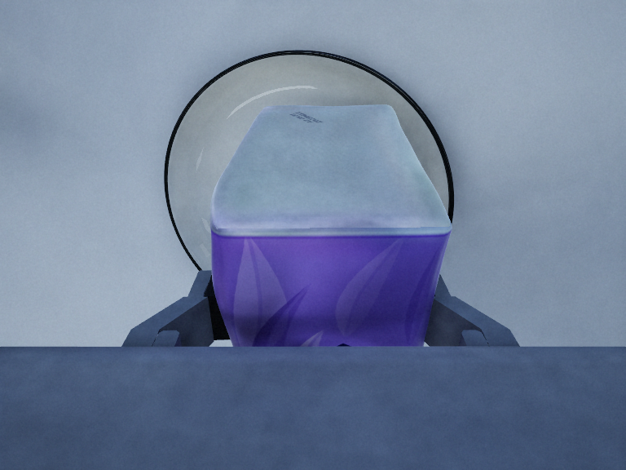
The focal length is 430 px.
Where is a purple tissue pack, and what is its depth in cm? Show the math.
Location: (323, 198)
Edge pixels: (210, 225), (451, 225)
Apparent span = 451 − 210 = 241 px
Physical span ≈ 6.1 cm
Depth = focal length × physical span ÷ apparent span = 430 × 6.1 ÷ 241 = 10.9 cm
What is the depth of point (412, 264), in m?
0.112
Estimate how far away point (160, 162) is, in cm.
30.9
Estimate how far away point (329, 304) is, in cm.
11.7
